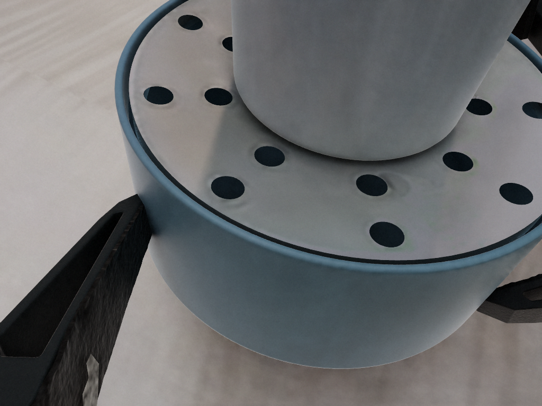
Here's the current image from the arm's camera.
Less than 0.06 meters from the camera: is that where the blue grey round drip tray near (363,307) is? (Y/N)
N
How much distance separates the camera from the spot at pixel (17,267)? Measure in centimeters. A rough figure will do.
Maybe 20 centimeters.
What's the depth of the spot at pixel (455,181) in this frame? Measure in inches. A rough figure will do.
4 inches.
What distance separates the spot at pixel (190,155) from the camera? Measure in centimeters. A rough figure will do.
The depth is 11 centimeters.
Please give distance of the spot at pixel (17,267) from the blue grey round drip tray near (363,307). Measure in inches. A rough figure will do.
Close to 6 inches.
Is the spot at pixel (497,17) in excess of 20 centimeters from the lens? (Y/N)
N
